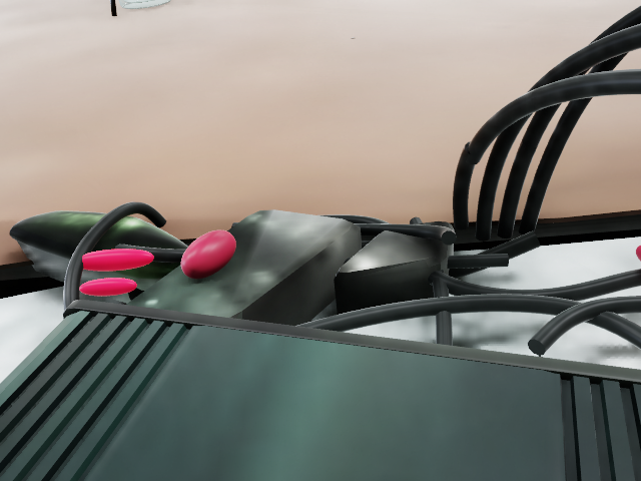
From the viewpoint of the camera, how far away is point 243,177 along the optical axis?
27.0cm

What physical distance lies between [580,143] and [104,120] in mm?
266

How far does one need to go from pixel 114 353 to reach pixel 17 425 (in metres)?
0.02

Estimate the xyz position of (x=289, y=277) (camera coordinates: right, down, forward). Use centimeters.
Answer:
(-0.9, 1.1, 17.5)

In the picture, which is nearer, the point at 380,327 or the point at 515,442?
the point at 515,442

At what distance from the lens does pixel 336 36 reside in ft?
1.59

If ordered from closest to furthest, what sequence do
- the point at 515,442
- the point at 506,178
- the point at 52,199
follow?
the point at 515,442 < the point at 506,178 < the point at 52,199

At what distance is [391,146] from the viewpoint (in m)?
0.28

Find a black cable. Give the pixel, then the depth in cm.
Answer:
[629, 43], 14.1 cm

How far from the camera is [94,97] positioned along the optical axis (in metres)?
0.40

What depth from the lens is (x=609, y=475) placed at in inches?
2.83

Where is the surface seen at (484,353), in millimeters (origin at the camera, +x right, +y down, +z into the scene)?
(25, 17, 89)

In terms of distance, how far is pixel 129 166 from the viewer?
294mm

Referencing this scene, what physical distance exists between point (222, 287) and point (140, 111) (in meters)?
0.23

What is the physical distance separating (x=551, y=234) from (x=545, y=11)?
0.31 metres

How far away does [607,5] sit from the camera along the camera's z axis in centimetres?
48.8

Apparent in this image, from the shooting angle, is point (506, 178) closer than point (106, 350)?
No

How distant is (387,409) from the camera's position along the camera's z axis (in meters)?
0.08
